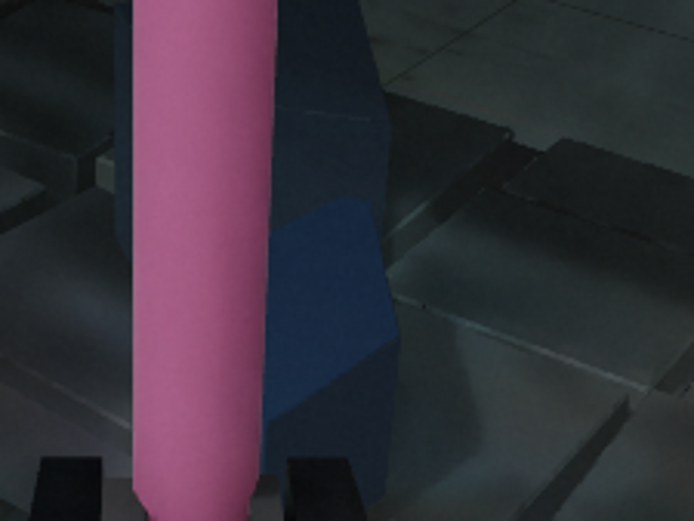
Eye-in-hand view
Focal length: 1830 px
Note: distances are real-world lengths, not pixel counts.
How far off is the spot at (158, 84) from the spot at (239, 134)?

5 mm

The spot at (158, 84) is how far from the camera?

102 mm

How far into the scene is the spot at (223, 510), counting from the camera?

115 mm

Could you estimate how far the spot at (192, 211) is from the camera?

105 mm

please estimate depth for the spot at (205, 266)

107 mm

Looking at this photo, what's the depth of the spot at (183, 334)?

109 mm

